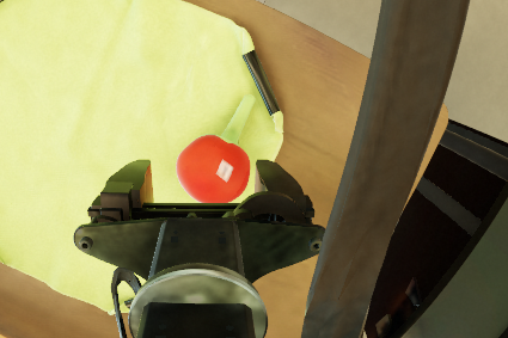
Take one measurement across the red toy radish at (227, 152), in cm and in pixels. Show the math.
True size ≈ 4.1 cm
Opposite edges: (210, 133), (249, 177)
Size in the image = sqrt((249 - 210)^2 + (177 - 133)^2) = 59 px
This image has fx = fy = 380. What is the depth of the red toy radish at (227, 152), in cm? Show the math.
Distance = focal length * true size / size in the image = 380 * 4.1 / 59 = 26.4 cm
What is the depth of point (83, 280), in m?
0.329
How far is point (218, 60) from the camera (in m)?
0.277
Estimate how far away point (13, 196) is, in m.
0.311
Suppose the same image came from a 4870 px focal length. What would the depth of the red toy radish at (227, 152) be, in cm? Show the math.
Distance = focal length * true size / size in the image = 4870 * 4.1 / 59 = 338.4 cm
